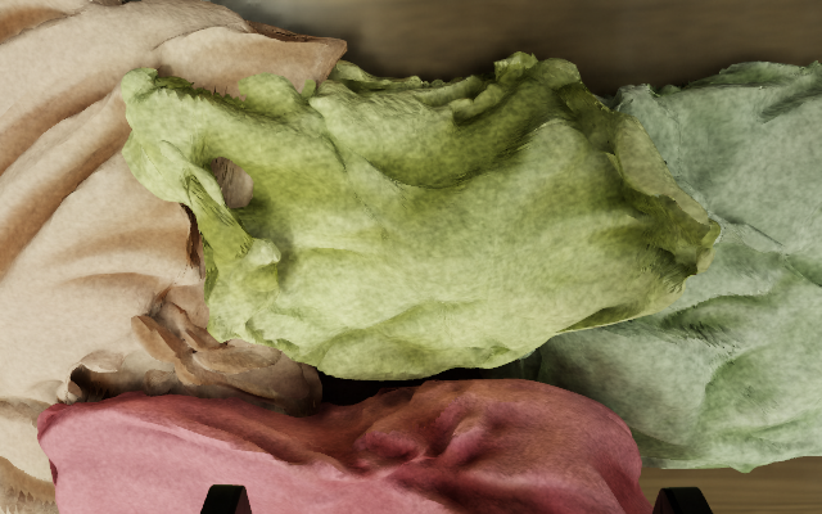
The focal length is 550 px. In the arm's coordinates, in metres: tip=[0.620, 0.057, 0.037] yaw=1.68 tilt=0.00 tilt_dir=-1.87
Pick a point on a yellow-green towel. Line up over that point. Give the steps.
Yellow-green towel: at (361, 183)
Spot straight below the gripper: (434, 296)
Gap right in the picture: about -0.024 m
Gap up in the picture: about 0.043 m
Picture right, in the arm's axes = (cos(yaw), sin(yaw)) = (cos(1.68), sin(1.68)) = (-0.109, 0.994)
Picture up, in the arm's axes = (-sin(yaw), cos(yaw)) = (-0.994, -0.109)
Move = gap right * picture right + gap up * picture up = -0.024 * (-0.109, 0.994) + 0.043 * (-0.994, -0.109) = (-0.040, -0.029) m
Goal = tip + move = (0.620, 0.057) + (-0.040, -0.029) = (0.580, 0.028) m
Length of the move = sqrt((-0.040)^2 + (-0.029)^2) = 0.049 m
Lined up before moving (within 0.02 m)? 0.049 >= 0.02, so no
